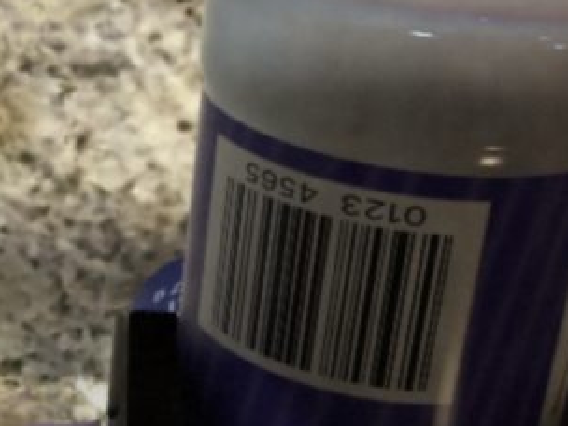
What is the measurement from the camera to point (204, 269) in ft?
0.466

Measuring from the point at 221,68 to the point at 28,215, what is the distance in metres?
0.273

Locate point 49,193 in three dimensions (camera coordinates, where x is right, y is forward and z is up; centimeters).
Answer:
(-6.8, 39.3, 0.6)

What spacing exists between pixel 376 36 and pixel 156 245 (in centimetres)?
28.9

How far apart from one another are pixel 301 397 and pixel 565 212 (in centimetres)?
3.1

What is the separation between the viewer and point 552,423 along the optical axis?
146 millimetres

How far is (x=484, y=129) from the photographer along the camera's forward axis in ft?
0.404

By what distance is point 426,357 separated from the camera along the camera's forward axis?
0.434 ft

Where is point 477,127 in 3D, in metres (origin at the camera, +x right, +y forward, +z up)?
(0.017, 0.123, 0.008)

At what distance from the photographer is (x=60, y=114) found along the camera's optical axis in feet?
1.244

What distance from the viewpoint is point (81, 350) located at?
426mm

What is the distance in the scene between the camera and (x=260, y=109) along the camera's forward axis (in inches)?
5.09

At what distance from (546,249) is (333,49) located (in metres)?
0.029

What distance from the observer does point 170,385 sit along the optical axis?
0.469ft

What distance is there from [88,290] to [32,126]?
0.059m

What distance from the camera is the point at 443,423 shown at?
136 mm

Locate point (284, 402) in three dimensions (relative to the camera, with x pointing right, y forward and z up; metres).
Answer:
(0.000, 0.137, -0.019)
